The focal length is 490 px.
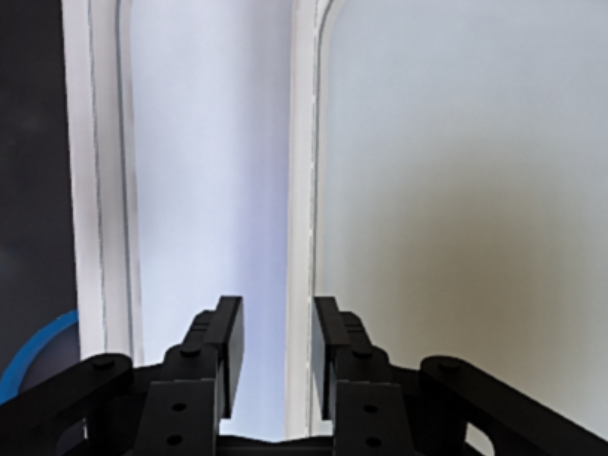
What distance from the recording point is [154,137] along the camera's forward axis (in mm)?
196

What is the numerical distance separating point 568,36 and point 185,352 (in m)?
0.248

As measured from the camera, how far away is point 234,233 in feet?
0.679

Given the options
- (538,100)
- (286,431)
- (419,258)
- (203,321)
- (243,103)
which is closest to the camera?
(203,321)

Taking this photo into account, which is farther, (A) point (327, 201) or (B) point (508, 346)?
(B) point (508, 346)

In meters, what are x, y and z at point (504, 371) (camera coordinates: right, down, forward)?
(0.100, 0.073, 0.243)

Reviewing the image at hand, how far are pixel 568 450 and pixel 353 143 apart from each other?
0.531 ft

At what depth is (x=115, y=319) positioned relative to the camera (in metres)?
0.176

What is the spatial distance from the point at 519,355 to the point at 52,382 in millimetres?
222

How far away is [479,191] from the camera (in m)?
0.241

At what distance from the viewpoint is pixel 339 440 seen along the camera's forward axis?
0.240ft

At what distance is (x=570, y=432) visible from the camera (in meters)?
0.085

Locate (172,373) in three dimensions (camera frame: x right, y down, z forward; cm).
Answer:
(-2.8, 3.1, 10.1)

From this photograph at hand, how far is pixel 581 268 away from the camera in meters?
0.258

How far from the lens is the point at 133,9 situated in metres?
0.195

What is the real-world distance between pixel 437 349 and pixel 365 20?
15.4 centimetres

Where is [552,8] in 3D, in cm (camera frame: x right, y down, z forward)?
(12.0, -10.6, 25.4)

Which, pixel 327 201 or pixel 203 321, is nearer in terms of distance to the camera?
pixel 203 321

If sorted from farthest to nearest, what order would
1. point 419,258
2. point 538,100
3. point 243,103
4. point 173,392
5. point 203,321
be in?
point 538,100 → point 419,258 → point 243,103 → point 203,321 → point 173,392

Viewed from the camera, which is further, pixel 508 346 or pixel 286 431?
pixel 508 346

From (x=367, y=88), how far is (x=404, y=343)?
0.386 ft

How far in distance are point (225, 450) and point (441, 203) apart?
7.14 inches

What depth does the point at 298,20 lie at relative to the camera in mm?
192
